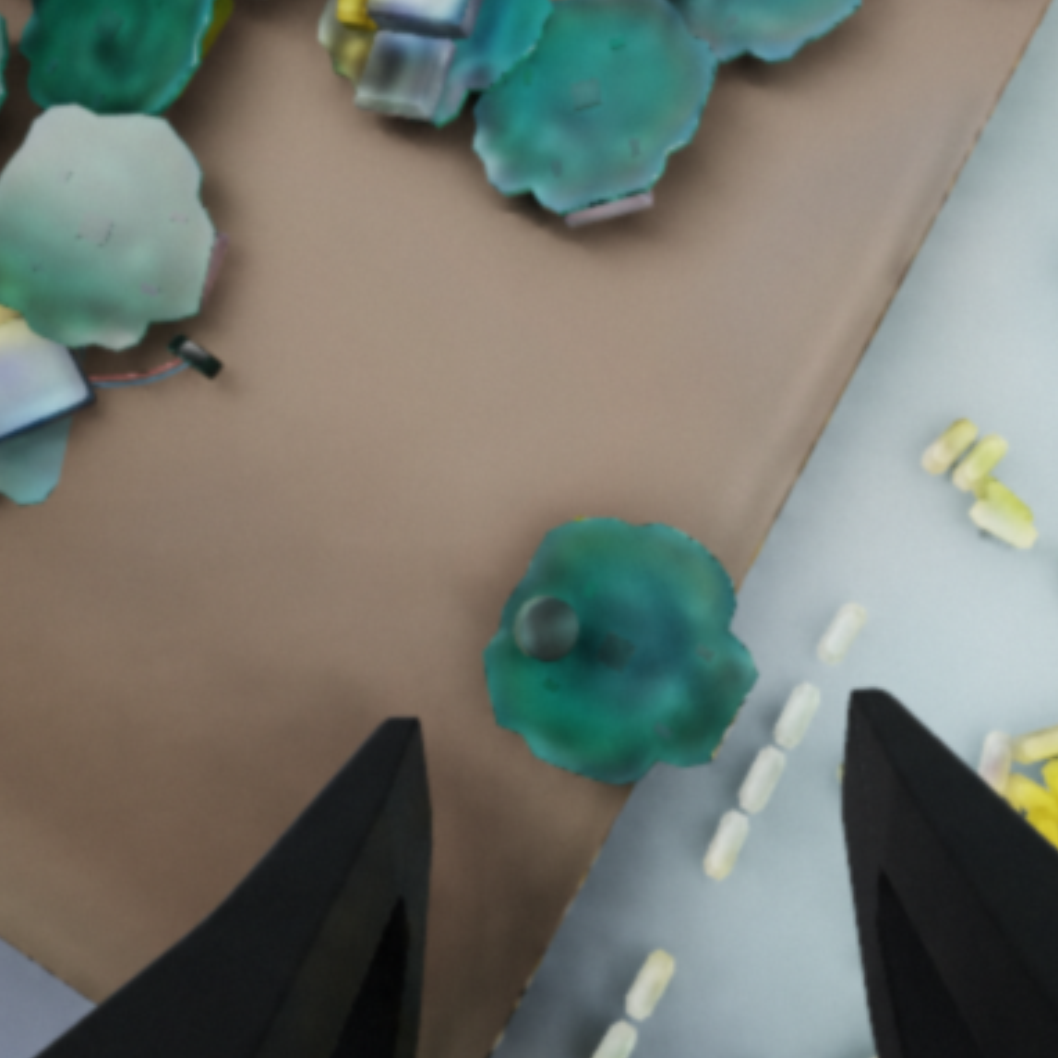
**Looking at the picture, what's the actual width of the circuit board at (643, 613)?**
~1.0 inches.

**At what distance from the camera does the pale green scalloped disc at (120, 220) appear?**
~5.4 inches.

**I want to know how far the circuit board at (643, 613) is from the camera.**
~4.9 inches.

